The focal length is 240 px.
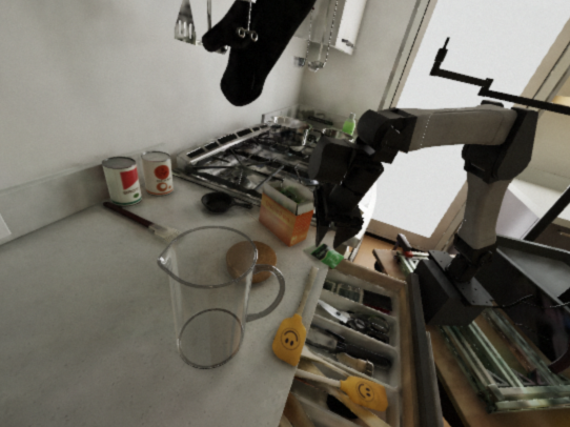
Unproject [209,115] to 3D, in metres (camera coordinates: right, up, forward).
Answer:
(-0.302, 0.403, 1.019)

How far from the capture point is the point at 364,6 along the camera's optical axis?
1.56 metres

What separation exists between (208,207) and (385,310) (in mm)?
599

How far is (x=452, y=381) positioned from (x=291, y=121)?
1.26 metres

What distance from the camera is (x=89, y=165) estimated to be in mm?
637

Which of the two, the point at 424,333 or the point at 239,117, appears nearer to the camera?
the point at 424,333

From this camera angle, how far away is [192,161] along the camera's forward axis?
0.89 m

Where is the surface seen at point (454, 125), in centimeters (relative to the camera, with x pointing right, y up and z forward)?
(27.2, 14.1, 37.4)

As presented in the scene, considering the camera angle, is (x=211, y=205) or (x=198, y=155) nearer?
(x=211, y=205)

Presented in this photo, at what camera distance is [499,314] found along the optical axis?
739 mm

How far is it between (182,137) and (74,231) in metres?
0.48

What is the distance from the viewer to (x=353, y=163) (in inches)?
15.21

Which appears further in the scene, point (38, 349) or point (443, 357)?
point (443, 357)

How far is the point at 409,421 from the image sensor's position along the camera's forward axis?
43.7 centimetres

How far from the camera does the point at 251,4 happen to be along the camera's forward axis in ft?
1.75

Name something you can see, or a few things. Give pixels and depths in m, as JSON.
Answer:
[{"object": "hanging black oven mitt", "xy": [288, 3], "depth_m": 0.555}, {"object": "red label can", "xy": [126, 176], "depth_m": 0.645}, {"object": "clear container", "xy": [219, 269], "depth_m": 0.416}, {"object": "drawer", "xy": [424, 410], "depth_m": 0.423}]

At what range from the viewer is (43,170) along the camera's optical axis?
56.6 centimetres

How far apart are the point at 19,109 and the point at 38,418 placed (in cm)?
52.4
